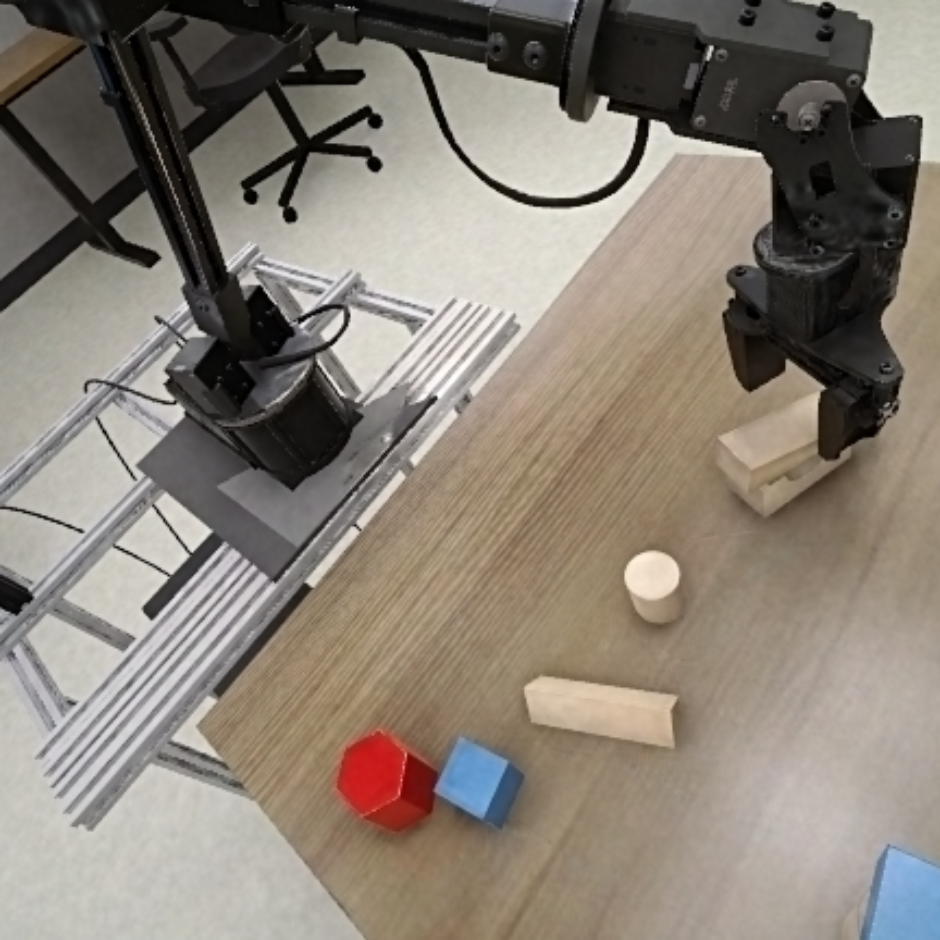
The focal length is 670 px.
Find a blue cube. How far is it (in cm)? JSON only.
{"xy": [486, 797], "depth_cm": 32.4}
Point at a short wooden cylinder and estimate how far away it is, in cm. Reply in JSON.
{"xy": [651, 571], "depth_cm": 35.9}
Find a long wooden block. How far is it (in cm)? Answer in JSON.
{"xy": [764, 460], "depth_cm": 35.4}
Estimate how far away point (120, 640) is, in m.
0.91
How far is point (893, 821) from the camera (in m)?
0.28
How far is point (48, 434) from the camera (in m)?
0.77
